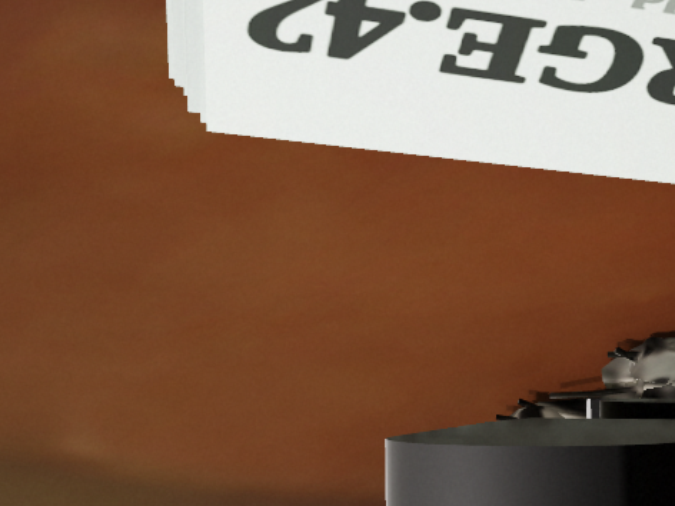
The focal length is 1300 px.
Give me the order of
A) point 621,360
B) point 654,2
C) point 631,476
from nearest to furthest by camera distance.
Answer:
point 631,476 → point 654,2 → point 621,360

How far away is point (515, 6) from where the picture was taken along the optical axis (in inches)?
4.44

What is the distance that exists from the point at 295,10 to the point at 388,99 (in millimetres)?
14

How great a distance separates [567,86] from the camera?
0.396 feet

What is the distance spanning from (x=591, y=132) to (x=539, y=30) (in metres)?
0.015

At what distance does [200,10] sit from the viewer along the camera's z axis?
0.369 feet

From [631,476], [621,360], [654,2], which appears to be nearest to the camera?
[631,476]

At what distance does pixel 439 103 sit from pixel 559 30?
0.013 m

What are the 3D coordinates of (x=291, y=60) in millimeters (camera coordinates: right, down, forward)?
(-4, -17, 116)

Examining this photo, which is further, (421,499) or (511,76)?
(511,76)

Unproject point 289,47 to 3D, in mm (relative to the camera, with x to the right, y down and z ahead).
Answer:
(-4, -18, 115)

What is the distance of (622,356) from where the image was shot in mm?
256

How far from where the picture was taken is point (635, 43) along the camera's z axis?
117 millimetres

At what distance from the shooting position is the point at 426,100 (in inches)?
4.77

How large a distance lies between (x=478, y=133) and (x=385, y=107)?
0.010 m

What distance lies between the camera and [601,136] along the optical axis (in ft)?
0.417

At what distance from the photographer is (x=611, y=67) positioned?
0.391 feet

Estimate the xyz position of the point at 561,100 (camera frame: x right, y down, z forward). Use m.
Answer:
(0.021, -0.014, 0.122)

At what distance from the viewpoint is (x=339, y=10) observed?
112 mm

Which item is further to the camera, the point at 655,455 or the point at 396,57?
the point at 396,57

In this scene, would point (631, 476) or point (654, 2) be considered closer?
point (631, 476)

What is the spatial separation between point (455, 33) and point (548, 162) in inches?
0.83
